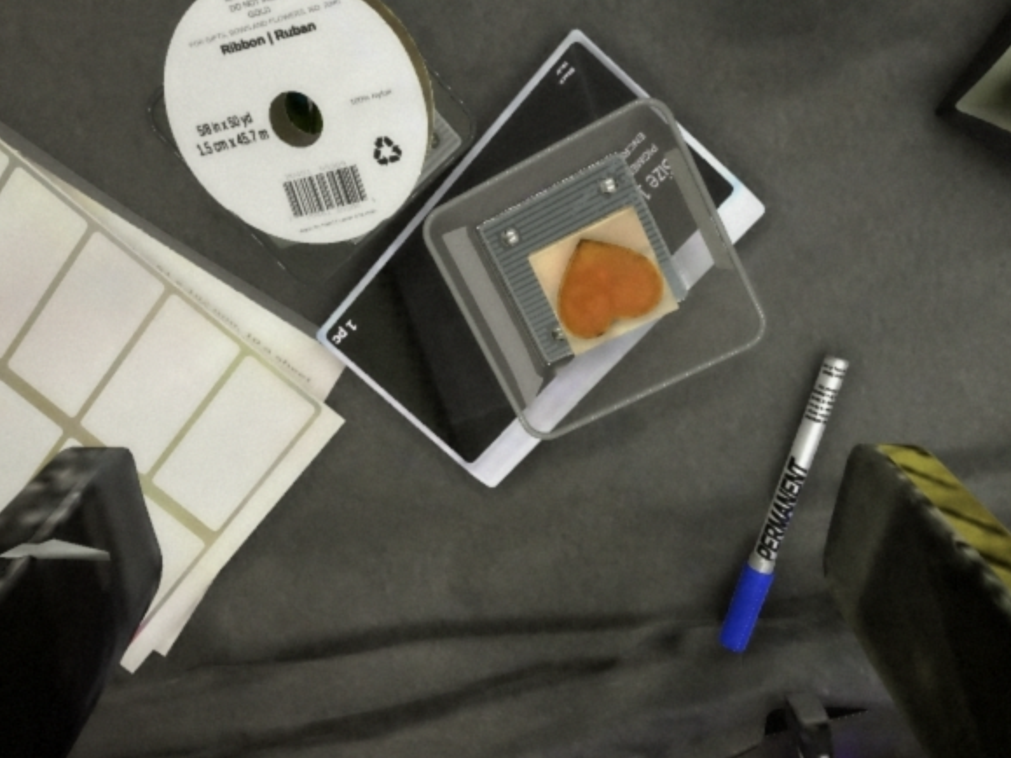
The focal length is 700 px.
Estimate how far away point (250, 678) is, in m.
0.42
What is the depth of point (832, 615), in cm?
36.8
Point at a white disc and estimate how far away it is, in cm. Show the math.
Position in the image: (308, 175)
Endpoints: (209, 192), (390, 11)
Size in the image = sqrt((390 - 209)^2 + (192 - 11)^2) = 256 px
Actual size: about 10.0 cm
Distance = focal length * actual size / size in the image = 700 * 10.0 / 256 = 27.3 cm
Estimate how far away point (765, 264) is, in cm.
34.3
